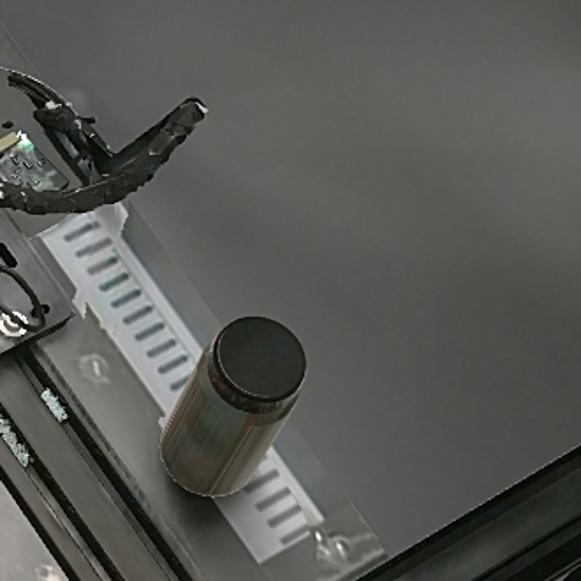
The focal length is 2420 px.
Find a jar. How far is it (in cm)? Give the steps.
Position in the image: (233, 426)
Edge pixels: (178, 398), (267, 451)
Size in pixels = √((267 - 178)² + (451 - 398)²) = 104 px
Real size ≈ 5.1 cm
Depth = focal length × real size / size in pixels = 2420 × 5.1 / 104 = 118.7 cm
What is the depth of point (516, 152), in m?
1.34
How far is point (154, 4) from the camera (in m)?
1.32
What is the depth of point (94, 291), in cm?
124.4
